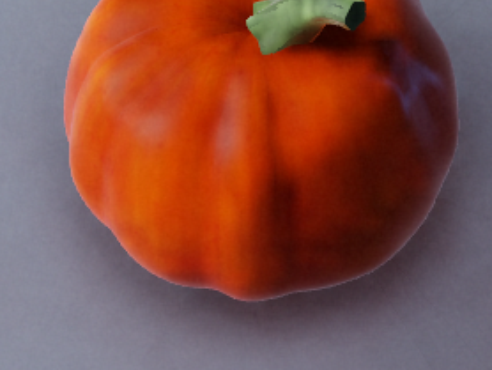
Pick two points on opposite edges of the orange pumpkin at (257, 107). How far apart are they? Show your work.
Real size ~ 7.8 cm
Edge pixels: (69, 145), (452, 68)
Size in the image = sqrt((452 - 69)**2 + (145 - 68)**2) = 391 px
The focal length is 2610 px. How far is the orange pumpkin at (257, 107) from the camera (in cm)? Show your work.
Depth = focal length * real size / size in the image = 2610 * 7.8 / 391 = 52.1 cm
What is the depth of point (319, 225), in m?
0.503
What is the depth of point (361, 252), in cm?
51.2
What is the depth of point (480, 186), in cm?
55.3
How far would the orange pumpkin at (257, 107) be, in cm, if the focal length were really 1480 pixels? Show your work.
Depth = focal length * real size / size in the image = 1480 * 7.8 / 391 = 29.5 cm
